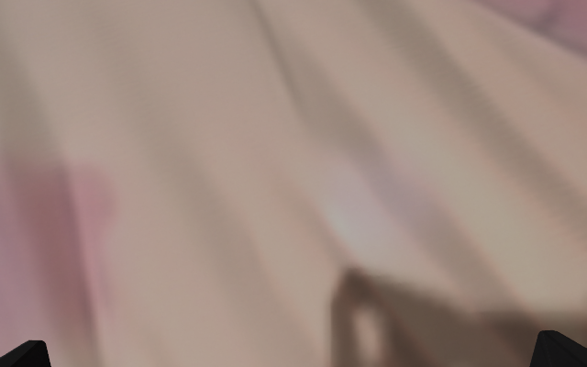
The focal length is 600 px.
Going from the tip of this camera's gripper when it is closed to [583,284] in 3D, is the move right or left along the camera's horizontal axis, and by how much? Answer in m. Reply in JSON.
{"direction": "right", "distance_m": 0.108}

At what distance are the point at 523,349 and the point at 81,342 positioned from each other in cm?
16.1

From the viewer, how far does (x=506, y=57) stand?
266 mm

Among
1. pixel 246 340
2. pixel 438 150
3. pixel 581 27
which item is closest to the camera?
pixel 246 340

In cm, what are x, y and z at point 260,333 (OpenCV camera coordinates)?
(-1.2, 5.5, 22.0)

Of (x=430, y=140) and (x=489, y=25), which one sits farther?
(x=489, y=25)

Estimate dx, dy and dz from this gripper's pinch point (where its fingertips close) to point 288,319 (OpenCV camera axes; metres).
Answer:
(-0.001, 0.018, 0.111)

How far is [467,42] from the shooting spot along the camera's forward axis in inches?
10.66

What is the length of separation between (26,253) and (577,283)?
213mm

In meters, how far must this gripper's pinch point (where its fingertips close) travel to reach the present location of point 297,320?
0.112

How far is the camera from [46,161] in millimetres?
257

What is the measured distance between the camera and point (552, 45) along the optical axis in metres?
0.267

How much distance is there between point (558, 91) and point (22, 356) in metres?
0.235

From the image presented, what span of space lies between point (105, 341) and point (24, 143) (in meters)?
0.098

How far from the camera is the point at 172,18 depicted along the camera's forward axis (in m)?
0.286

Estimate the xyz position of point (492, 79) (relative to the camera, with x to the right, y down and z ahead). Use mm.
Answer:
(87, -46, 262)

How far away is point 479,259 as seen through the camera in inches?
8.93

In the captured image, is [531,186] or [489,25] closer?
[531,186]

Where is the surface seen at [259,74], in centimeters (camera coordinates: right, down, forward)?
(-1.6, -4.9, 26.9)

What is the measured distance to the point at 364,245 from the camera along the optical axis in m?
0.232

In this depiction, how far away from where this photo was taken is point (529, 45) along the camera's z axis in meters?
0.268

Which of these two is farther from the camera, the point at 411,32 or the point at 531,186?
the point at 411,32

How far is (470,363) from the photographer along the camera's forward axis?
0.211 metres

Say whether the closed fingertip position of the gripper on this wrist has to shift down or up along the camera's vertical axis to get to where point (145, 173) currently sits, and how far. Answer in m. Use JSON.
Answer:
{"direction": "up", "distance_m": 0.037}

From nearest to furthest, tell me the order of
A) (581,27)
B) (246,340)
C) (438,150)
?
(246,340) → (438,150) → (581,27)

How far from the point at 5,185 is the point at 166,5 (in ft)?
0.370

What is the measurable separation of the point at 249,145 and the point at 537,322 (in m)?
0.131
